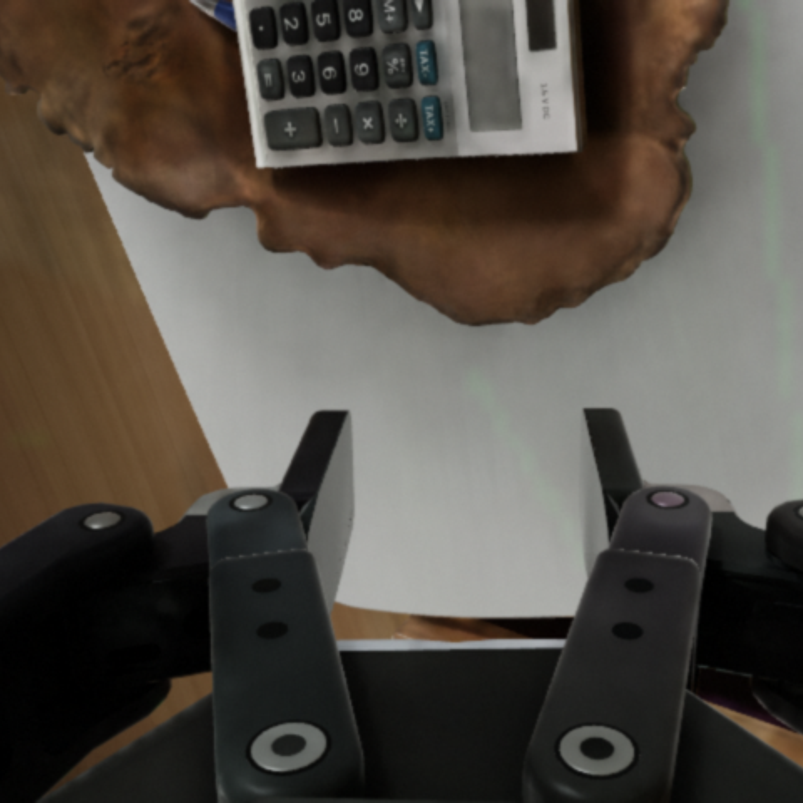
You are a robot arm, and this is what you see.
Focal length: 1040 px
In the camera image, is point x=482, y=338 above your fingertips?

yes

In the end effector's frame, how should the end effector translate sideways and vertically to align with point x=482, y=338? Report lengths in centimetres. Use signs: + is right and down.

[+0.2, +5.1]

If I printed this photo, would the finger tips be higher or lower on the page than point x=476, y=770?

higher

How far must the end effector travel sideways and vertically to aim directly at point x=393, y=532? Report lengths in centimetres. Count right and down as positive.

[-4.2, +15.9]

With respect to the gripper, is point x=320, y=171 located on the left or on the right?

left

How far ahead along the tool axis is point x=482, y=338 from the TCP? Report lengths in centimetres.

24.9

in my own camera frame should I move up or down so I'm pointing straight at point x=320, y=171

up

